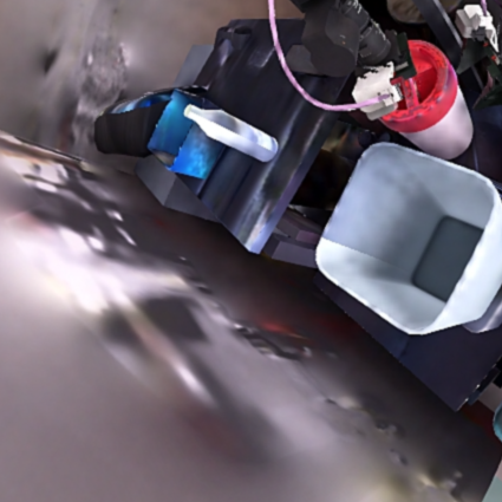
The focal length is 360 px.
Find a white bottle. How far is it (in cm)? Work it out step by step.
Location: (243, 138)
Opposite edges: (224, 143), (237, 118)
Span in the image = √((237 − 224)² + (143 − 118)²) = 28 px
Real span ≈ 5.6 cm
Depth = focal length × real span ÷ span in the image = 360 × 5.6 ÷ 28 = 72.0 cm
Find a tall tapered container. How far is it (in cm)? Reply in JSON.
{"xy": [418, 234], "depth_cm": 44.9}
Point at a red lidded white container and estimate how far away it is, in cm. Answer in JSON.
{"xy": [449, 136], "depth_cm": 57.8}
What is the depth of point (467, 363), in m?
0.534
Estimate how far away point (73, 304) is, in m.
0.570
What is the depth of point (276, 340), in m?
0.800
